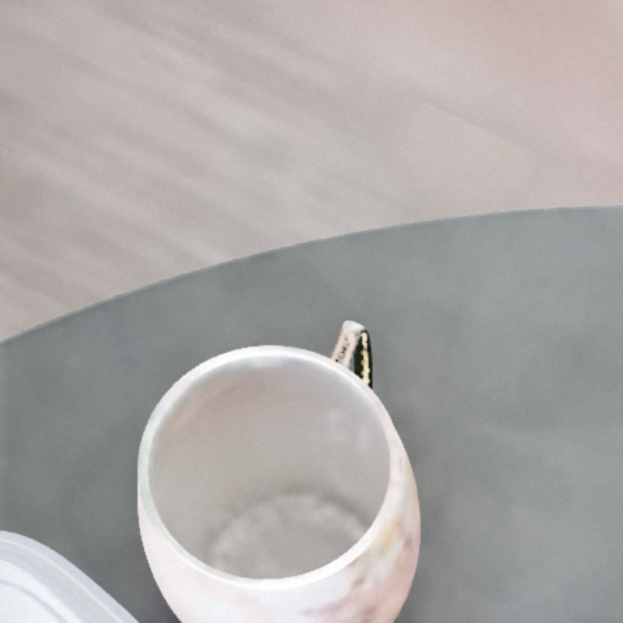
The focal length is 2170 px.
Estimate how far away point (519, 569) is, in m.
0.77
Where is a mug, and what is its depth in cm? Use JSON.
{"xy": [321, 514], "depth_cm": 78.4}
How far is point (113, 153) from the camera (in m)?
1.80
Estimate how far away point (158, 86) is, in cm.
183.1
